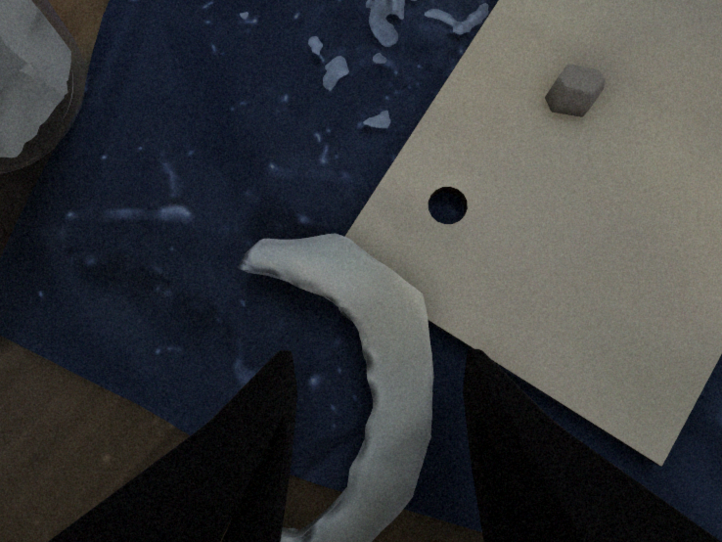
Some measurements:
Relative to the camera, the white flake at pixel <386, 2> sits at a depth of 14.9 centimeters.
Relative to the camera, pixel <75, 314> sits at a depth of 14.1 centimeters.
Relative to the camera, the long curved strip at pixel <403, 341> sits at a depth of 11.9 centimeters.
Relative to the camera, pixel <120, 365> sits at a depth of 13.9 centimeters.
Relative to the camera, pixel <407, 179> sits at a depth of 13.8 centimeters.
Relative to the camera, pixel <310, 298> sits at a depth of 13.9 centimeters.
